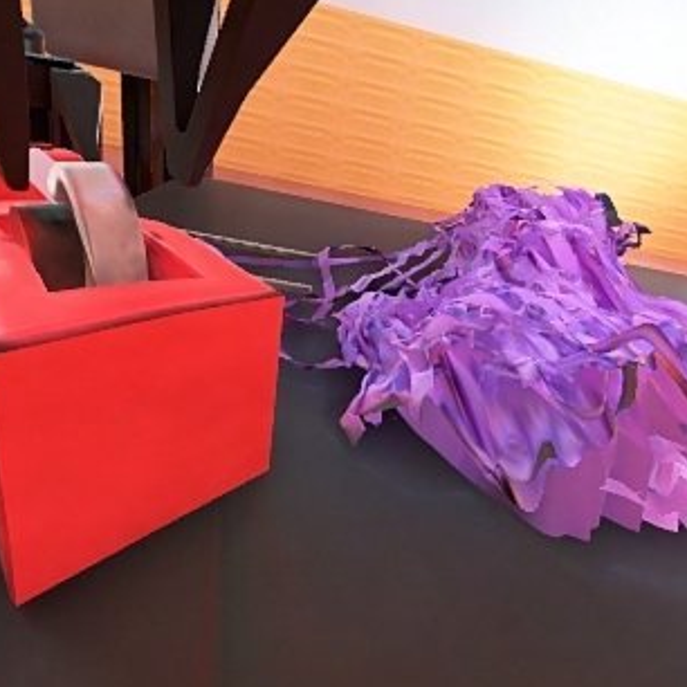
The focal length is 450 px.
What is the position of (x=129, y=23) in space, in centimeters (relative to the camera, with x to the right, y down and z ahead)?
(-21.7, -33.9, 45.5)

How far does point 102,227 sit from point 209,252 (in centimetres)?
2.7

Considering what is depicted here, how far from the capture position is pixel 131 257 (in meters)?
0.122

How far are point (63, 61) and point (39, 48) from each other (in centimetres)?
8.6

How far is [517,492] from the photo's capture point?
15.1cm

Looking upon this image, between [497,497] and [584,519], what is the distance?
0.028m

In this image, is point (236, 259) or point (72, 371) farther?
point (236, 259)

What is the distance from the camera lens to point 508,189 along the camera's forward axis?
1.144 ft

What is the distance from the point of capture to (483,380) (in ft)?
0.537

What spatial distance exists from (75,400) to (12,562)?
3.9 cm

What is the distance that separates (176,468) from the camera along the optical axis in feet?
0.411

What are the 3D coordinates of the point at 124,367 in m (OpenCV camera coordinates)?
(-0.042, 0.003, 0.099)

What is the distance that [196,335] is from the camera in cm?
10.6

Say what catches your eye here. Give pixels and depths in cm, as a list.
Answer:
- red tape dispenser (61, 474): 10.4 cm

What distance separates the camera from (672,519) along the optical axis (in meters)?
0.147

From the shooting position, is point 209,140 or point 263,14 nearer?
point 263,14

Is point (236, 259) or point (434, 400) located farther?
point (236, 259)

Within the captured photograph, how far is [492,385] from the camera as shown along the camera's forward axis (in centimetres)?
15.9
